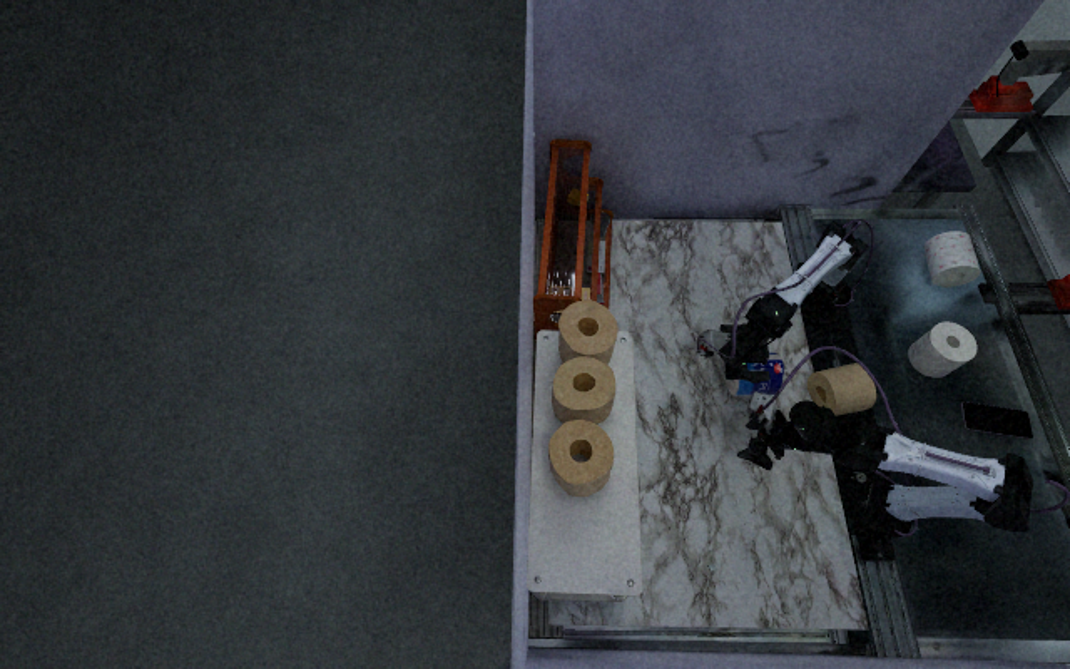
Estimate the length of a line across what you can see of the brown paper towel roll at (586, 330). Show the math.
Real size: about 11.3 cm
Opposite edges: (558, 330), (618, 332)
Apparent size = sqrt((618 - 558)^2 + (332 - 330)^2) = 60 px
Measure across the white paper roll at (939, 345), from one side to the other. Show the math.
Real size: about 11.2 cm
Opposite edges: (929, 331), (955, 369)
Apparent size = sqrt((955 - 929)^2 + (369 - 331)^2) = 46 px
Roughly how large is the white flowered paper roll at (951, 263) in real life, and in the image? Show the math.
Real size: about 15.7 cm
Opposite edges: (943, 232), (958, 285)
Apparent size = sqrt((958 - 943)^2 + (285 - 232)^2) = 55 px
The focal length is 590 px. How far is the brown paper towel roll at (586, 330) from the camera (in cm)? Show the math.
Depth = focal length * real size / apparent size = 590 * 11.3 / 60 = 111.1 cm
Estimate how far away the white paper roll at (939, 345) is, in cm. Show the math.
Depth = focal length * real size / apparent size = 590 * 11.2 / 46 = 143.7 cm
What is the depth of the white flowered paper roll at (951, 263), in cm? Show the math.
Depth = focal length * real size / apparent size = 590 * 15.7 / 55 = 168.4 cm
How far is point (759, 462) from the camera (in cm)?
126.9
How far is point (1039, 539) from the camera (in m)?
1.363
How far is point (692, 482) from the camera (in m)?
1.431
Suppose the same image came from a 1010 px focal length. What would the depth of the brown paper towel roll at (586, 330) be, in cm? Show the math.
Depth = focal length * real size / apparent size = 1010 * 11.3 / 60 = 190.2 cm
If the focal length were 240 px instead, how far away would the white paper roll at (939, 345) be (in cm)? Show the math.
Depth = focal length * real size / apparent size = 240 * 11.2 / 46 = 58.4 cm
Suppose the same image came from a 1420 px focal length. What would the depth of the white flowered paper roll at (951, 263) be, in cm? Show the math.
Depth = focal length * real size / apparent size = 1420 * 15.7 / 55 = 405.3 cm
